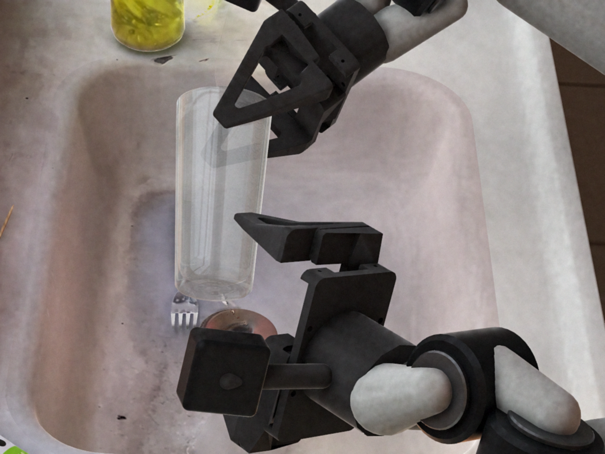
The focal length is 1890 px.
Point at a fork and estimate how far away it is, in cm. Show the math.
Pixel: (189, 304)
Edges: (171, 310), (198, 310)
Size in pixels = 198 − 171 = 27 px
Physical size ≈ 2.1 cm
Distance from the camera = focal length × physical size / size in pixels = 1890 × 2.1 / 27 = 147.0 cm
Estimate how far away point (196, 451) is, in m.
1.369
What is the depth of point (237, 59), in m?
1.588
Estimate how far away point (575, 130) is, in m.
3.053
